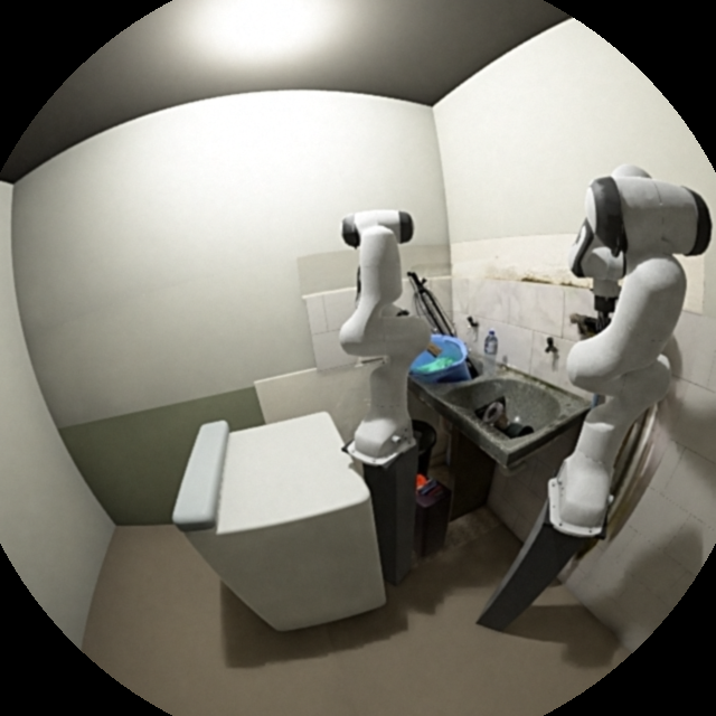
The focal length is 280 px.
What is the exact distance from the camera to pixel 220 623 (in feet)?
2.717

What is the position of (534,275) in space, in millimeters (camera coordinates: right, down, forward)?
(769, -359, 1008)

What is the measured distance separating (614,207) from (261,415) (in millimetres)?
1616

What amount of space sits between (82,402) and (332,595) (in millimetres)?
1723

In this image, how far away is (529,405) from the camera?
110.6cm

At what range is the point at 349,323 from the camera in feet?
2.449

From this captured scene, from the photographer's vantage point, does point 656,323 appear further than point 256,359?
No

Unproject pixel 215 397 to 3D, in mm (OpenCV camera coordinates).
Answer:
(-772, 215, 1359)

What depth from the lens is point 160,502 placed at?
1.386m

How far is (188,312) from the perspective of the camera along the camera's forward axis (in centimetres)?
120.0

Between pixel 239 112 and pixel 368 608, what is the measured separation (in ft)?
8.379

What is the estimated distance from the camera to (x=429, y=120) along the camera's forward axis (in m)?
1.255

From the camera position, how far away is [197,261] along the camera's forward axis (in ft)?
3.755

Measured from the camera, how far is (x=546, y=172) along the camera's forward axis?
76.4 centimetres

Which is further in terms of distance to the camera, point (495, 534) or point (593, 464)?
point (495, 534)

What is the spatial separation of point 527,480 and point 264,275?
67.69 inches

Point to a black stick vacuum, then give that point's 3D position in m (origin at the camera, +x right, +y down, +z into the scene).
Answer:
(436, 321), at (0.431, -0.199, 1.468)
